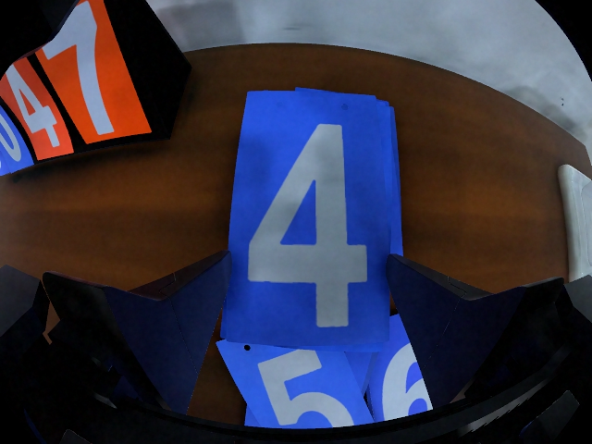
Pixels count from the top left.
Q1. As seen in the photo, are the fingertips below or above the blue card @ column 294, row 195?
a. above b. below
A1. b

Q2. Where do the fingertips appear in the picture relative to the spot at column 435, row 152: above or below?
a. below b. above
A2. a

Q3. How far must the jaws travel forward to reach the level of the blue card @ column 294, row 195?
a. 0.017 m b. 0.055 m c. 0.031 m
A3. a

